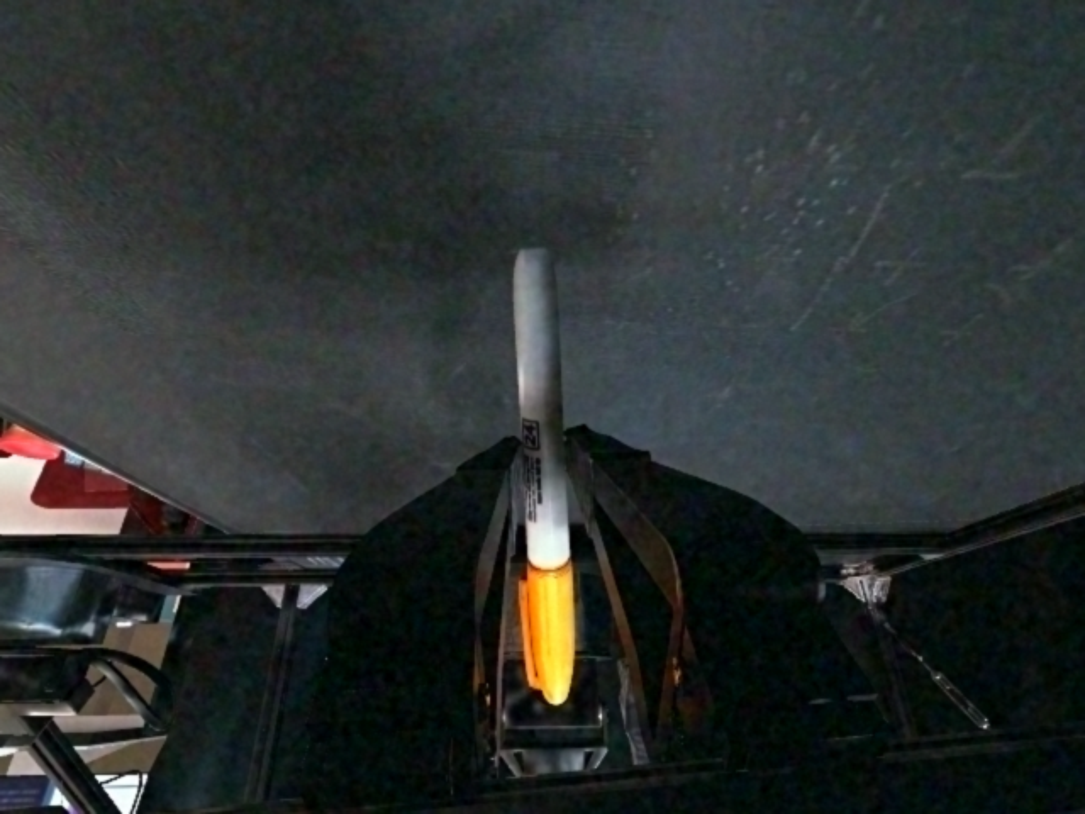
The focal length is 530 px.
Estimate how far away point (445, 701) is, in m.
0.065
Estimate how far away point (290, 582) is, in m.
0.676
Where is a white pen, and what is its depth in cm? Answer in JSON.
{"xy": [546, 379], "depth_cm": 13.5}
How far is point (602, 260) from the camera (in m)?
0.198
